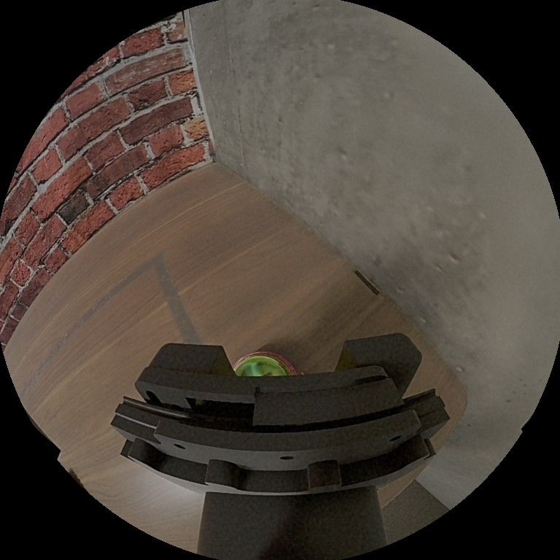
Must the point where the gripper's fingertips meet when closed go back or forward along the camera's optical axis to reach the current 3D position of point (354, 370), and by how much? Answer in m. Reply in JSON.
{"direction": "back", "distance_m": 0.110}

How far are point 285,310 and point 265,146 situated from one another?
25.0 cm

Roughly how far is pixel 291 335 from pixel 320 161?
0.205m

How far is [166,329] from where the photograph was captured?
22.3cm

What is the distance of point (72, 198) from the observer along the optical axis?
0.247m

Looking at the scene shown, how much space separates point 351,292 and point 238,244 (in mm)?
175

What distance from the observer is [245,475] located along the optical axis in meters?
0.027

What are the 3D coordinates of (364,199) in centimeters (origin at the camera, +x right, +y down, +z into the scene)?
(8.9, -8.6, 18.5)

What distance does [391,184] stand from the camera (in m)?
0.147

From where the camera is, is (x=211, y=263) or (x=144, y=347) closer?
(x=144, y=347)

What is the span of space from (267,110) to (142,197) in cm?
39.3

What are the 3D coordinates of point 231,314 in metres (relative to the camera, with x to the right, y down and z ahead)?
(-0.059, 0.042, 0.233)

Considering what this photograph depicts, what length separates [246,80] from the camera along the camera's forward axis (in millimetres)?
183

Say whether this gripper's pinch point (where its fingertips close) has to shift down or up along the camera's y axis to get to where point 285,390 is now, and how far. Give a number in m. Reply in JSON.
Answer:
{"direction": "up", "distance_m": 0.055}

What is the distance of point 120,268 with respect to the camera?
28.0 cm

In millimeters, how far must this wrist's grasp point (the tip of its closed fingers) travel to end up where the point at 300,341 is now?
69

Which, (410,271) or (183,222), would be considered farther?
(183,222)

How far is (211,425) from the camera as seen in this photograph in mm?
32

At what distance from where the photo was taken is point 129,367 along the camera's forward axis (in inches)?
7.64

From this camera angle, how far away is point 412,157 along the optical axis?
113mm

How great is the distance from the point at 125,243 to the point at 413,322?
0.519m

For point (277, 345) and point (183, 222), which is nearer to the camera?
point (277, 345)

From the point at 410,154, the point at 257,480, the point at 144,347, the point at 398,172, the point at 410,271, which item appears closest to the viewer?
the point at 257,480

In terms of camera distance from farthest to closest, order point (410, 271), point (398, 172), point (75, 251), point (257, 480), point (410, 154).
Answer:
point (75, 251) → point (410, 271) → point (398, 172) → point (410, 154) → point (257, 480)

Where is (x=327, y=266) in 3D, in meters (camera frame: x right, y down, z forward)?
(0.064, -0.018, 0.263)

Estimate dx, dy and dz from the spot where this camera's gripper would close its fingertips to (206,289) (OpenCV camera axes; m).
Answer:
(-0.104, -0.065, 0.105)
